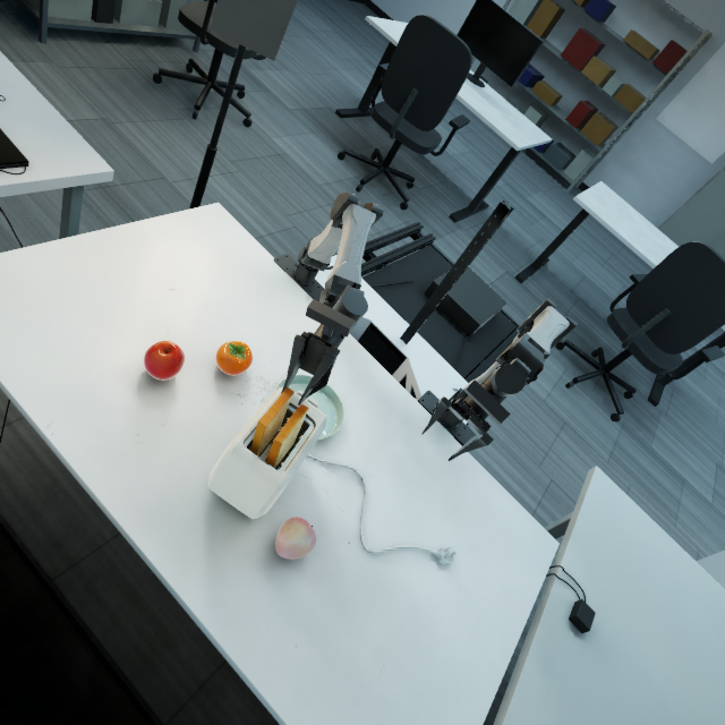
Q1. Is the red apple @ (155,359) at less than 60cm from the camera? Return a boolean.
A1. False

Q2. how much farther is the spot at (477,452) compared to the pink peach @ (292,537)
In centimetres, please. Roughly is fine. Leave out the unit.
A2. 160

Q3. Where along the depth axis is the charger @ (586,615), counting from the camera, in centimetres? Roughly is fine. Leave out the unit.
A3. 123

Q4. farther from camera: the spot at (150,210) or the white power cord @ (448,556)?
A4. spot at (150,210)

Q5. Camera distance of the spot at (28,310), in centimetres? Roughly is fine. Leave out the unit.
A5. 108

Q6. Which has more distance from the camera: the spot at (462,465) or the spot at (434,357)?
A6. spot at (434,357)

Q7. How much distance separates the camera from the spot at (334,315), in centimetres? Roughly is fine. Leave out the unit.
A7. 97

